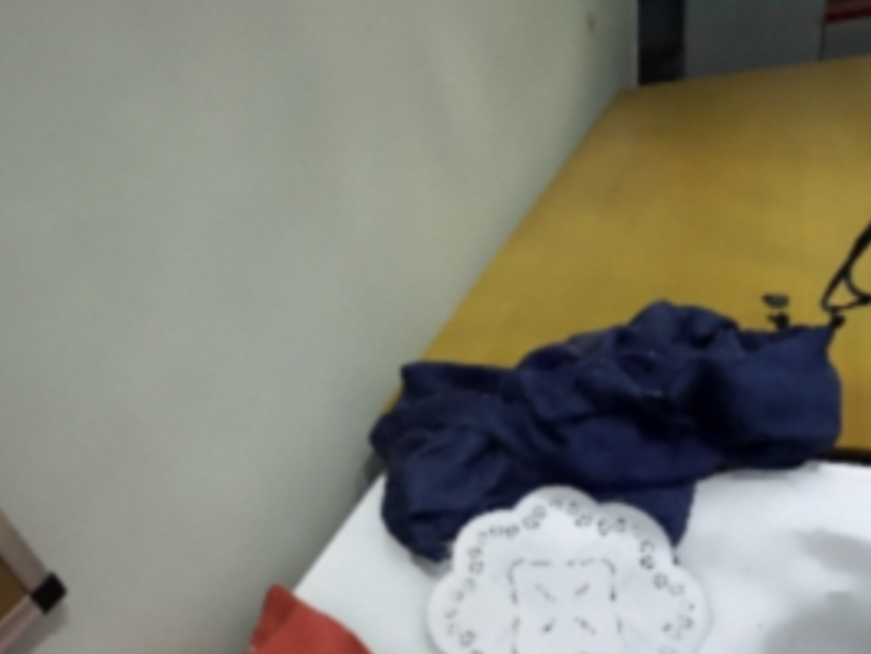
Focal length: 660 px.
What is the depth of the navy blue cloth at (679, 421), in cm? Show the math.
True span ~ 49.9 cm
Endpoints: (384, 461), (840, 400)
Span in the image = sqrt((840 - 384)**2 + (461 - 400)**2) = 460 px
Depth = focal length * true span / span in the image = 660 * 49.9 / 460 = 71.6 cm
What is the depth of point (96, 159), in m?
0.516
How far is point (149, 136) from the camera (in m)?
0.560
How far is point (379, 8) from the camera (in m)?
0.886
